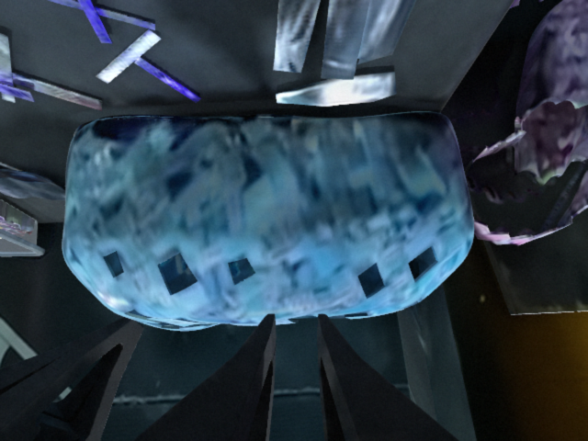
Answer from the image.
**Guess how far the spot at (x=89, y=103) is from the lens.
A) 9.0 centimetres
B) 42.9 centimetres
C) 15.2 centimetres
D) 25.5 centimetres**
C

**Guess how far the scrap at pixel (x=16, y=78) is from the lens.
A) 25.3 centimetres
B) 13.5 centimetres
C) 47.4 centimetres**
B

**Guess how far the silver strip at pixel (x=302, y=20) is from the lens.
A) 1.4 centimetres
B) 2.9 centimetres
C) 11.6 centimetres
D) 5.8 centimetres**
C

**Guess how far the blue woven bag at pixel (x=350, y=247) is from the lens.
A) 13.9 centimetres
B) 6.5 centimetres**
A

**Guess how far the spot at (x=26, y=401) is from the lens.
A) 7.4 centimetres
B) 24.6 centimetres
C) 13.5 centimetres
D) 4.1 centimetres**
C

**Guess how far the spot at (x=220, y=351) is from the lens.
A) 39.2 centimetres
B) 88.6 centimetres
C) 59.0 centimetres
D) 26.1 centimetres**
D

